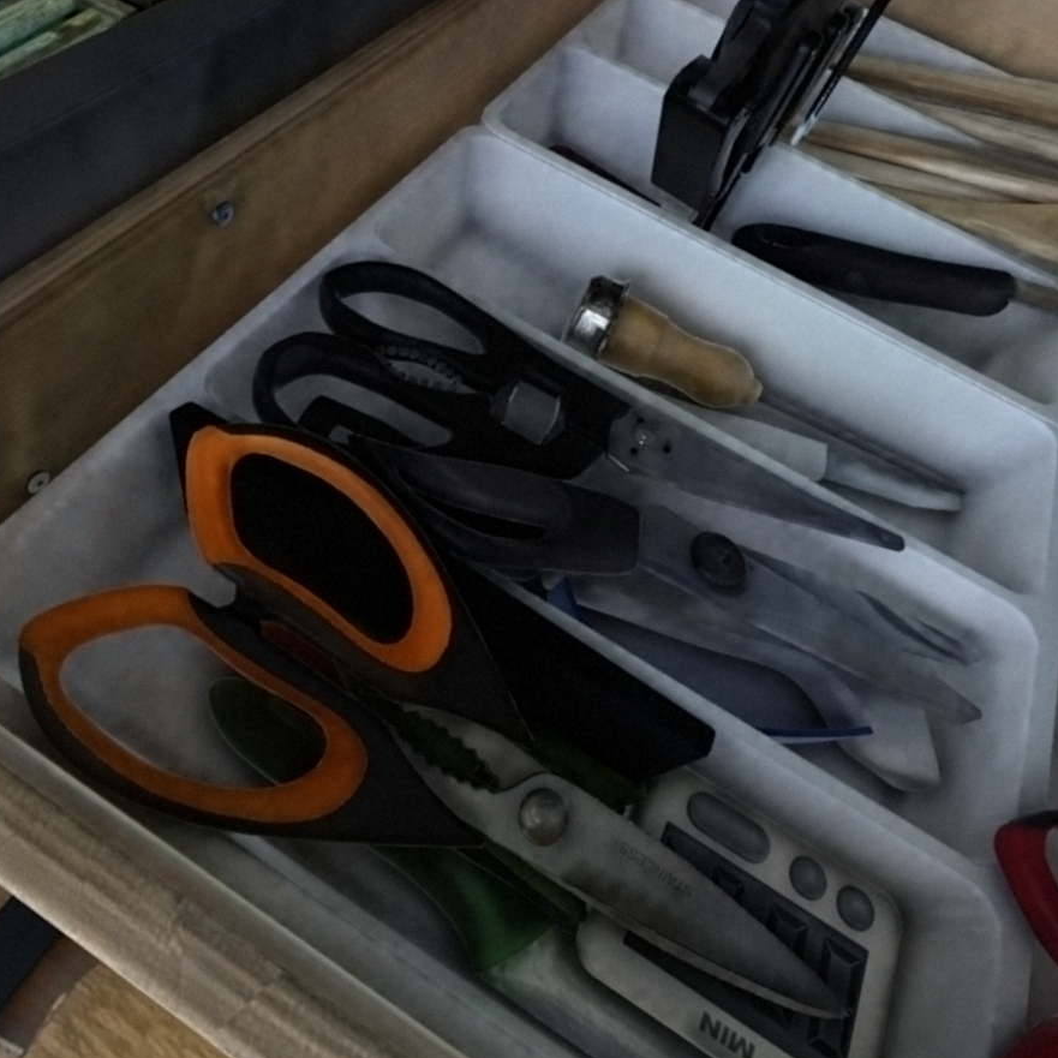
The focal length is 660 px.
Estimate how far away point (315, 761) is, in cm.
18.6
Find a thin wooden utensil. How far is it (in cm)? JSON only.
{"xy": [861, 72], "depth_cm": 39.6}
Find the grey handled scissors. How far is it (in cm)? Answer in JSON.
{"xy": [737, 578], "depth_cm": 19.6}
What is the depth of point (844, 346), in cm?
27.6
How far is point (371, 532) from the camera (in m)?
0.18
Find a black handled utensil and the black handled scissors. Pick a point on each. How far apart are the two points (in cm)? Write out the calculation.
Black handled utensil: pixel (799, 253), depth ~ 32.5 cm
Black handled scissors: pixel (359, 339), depth ~ 21.6 cm
Difference across the image ~ 21.2 cm
Depth difference = 32.5 - 21.6 = 10.9 cm
Straight-line distance = sqrt(difference across the image**2 + depth difference**2) = sqrt(21.2**2 + 10.9**2) = 23.8 cm
